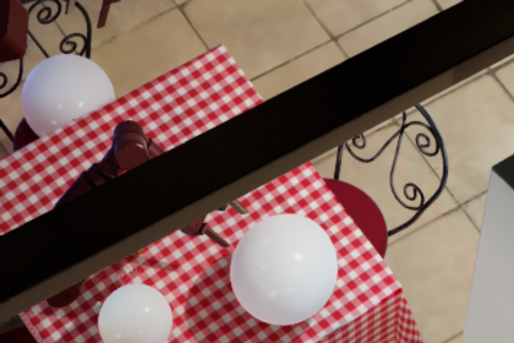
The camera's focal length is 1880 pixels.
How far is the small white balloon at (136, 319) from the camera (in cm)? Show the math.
Actual span ≈ 14.5 cm
Edges: (101, 337), (168, 304)
Apparent span = √((168 - 101)² + (337 - 304)²) = 75 px
Depth = focal length × actual span / apparent span = 1880 × 14.5 / 75 = 363.5 cm
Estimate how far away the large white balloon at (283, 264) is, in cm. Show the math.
Actual span ≈ 21.9 cm
Edges: (283, 214), (283, 324)
Apparent span = 324 - 214 = 110 px
Depth = focal length × actual span / apparent span = 1880 × 21.9 / 110 = 374.3 cm
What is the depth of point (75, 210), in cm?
199.9
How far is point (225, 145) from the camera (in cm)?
205.4
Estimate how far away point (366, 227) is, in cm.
427.0
